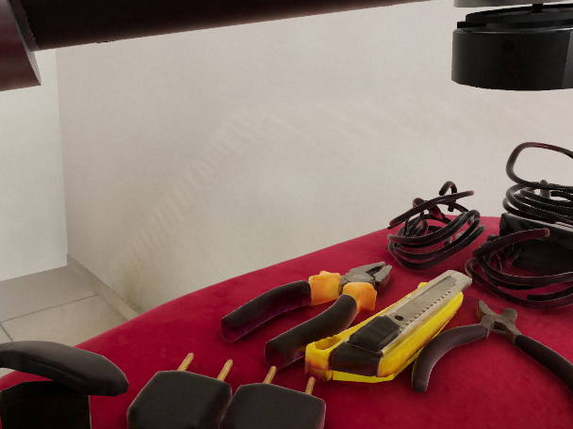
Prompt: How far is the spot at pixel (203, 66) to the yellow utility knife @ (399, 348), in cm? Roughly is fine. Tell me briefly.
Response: approx 110 centimeters

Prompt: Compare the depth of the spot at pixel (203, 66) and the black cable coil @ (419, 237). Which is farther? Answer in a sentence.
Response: That's the spot at pixel (203, 66).

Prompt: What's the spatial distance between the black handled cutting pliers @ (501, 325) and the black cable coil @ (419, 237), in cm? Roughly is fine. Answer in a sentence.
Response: The distance is about 9 centimeters.

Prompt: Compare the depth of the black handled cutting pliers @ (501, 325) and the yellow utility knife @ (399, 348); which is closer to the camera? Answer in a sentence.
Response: The yellow utility knife is closer to the camera.

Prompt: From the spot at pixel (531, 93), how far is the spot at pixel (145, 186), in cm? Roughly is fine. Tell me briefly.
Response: Just about 123 centimeters.

